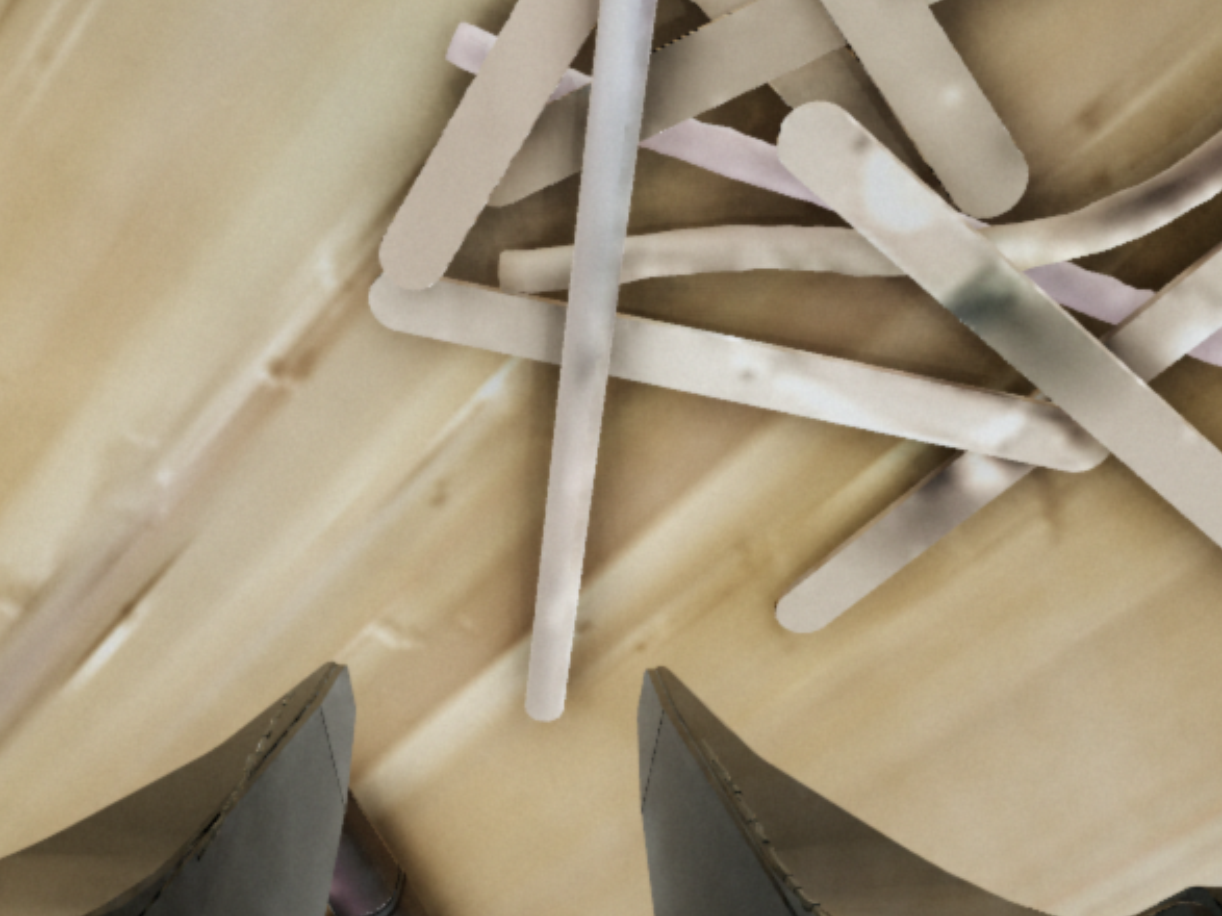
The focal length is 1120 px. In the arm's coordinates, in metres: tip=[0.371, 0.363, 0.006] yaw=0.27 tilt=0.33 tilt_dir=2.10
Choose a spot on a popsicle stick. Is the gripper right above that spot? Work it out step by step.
Popsicle stick: pixel (902, 21)
Going straight down, the gripper lands at: (531, 469)
Offset right in the image ≈ 0.047 m
Offset up in the image ≈ 0.071 m
Image right, in the arm's axes = (cos(yaw), sin(yaw)) = (cos(0.27), sin(0.27)) = (0.964, 0.267)
Image up, in the arm's axes = (-sin(yaw), cos(yaw)) = (-0.267, 0.964)
Move = offset right × image right + offset up × image up = 0.047 × (0.964, 0.267) + 0.071 × (-0.267, 0.964) = (0.026, 0.081) m
New position = tip + move = (0.371, 0.363) + (0.026, 0.081) = (0.397, 0.444) m
Distance to move = √(0.026² + 0.081²) = 0.085 m
Lined up (within 0.02 m)? 0.085 ≥ 0.02, so no
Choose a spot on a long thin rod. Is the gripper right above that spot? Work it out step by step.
Long thin rod: pixel (627, 1)
Going straight down, the gripper lands at: (531, 469)
Offset right in the image ≈ 0.012 m
Offset up in the image ≈ 0.073 m
Image right, in the arm's axes = (cos(yaw), sin(yaw)) = (cos(0.27), sin(0.27)) = (0.964, 0.267)
Image up, in the arm's axes = (-sin(yaw), cos(yaw)) = (-0.267, 0.964)
Move = offset right × image right + offset up × image up = 0.012 × (0.964, 0.267) + 0.073 × (-0.267, 0.964) = (-0.008, 0.074) m
New position = tip + move = (0.371, 0.363) + (-0.008, 0.074) = (0.363, 0.437) m
Distance to move = √((-0.008)² + 0.074²) = 0.074 m
Lined up (within 0.02 m)? 0.074 ≥ 0.02, so no
